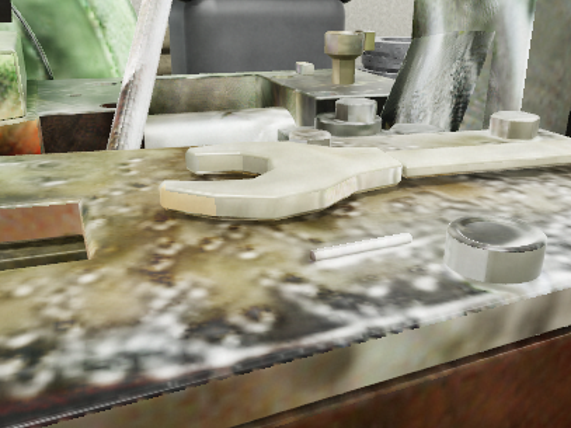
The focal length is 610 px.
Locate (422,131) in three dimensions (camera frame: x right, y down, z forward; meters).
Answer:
(0.068, -0.041, 0.299)

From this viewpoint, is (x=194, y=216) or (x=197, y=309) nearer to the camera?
(x=197, y=309)

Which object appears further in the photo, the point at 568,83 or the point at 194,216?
the point at 568,83

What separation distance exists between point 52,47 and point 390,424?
0.491 metres

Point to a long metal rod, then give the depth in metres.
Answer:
(152, 10), 0.360 metres

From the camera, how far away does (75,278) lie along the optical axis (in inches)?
5.21

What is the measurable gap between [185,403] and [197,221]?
7.4 cm

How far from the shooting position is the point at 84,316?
11.7cm

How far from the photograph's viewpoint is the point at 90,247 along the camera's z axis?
0.493ft

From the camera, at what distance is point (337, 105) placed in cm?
36.5

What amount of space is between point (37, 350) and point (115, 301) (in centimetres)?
2.0

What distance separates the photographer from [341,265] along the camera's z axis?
13.9 cm

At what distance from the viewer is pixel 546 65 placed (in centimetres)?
30.1

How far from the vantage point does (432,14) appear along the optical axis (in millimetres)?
366

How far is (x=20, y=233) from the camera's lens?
181 millimetres

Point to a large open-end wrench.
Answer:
(309, 184)

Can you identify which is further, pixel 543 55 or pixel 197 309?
pixel 543 55

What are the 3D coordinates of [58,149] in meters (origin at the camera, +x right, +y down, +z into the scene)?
(-0.126, -0.036, 0.345)
